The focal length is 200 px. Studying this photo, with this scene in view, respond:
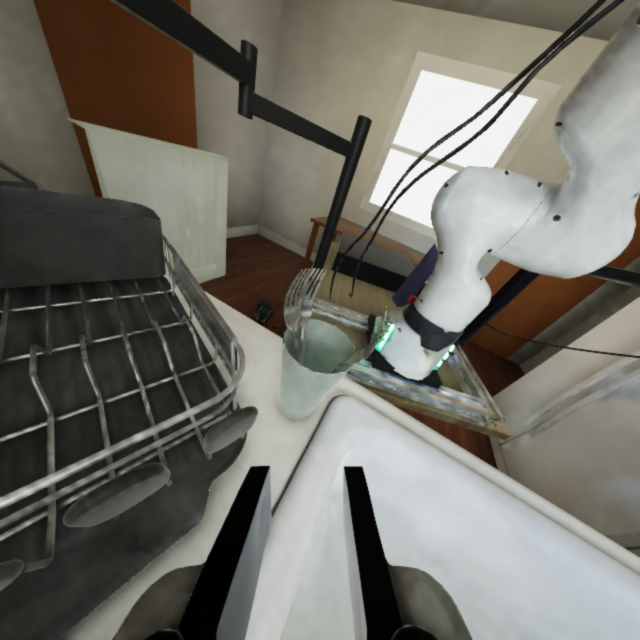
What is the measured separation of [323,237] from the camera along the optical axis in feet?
1.892

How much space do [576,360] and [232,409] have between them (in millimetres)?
1860

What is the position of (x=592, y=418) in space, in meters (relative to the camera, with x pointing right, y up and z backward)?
(1.316, -0.476, -0.976)

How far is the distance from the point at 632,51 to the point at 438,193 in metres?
0.183

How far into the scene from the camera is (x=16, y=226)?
0.738 feet

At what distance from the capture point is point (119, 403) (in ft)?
0.730

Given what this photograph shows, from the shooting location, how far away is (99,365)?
0.245m

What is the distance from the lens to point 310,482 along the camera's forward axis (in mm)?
223

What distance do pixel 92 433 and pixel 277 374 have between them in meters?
0.207

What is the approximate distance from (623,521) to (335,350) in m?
1.375

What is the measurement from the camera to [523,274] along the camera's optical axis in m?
0.548

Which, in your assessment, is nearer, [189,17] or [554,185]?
[189,17]

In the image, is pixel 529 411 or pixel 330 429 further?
pixel 529 411

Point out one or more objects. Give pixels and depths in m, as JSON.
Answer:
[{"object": "dish rack", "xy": [114, 493], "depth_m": 0.098}, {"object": "fork", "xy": [307, 301], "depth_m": 0.257}]

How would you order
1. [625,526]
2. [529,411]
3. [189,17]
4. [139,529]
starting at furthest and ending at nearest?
1. [529,411]
2. [625,526]
3. [189,17]
4. [139,529]

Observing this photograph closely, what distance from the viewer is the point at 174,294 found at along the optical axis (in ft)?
1.179

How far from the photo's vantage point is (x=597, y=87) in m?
0.188

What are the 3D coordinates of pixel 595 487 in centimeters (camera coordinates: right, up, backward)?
(115.7, -70.4, -84.9)
